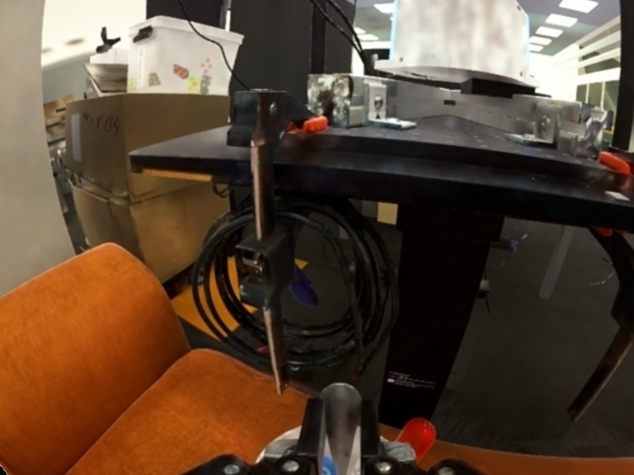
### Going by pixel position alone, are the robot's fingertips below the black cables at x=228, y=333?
Yes.

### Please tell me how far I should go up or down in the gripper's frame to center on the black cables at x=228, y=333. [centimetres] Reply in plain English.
The up/down offset of the black cables at x=228, y=333 from the tool axis, in gripper coordinates, is 2.8 centimeters down.

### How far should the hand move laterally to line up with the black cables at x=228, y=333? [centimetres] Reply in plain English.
The TCP must translate sideways to align with the black cables at x=228, y=333, by 11.4 centimeters to the left.

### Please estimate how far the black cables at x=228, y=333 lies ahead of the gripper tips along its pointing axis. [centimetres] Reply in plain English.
Moving straight along its axis, the tool tip reaches the level of the black cables at x=228, y=333 after 14.5 centimeters.

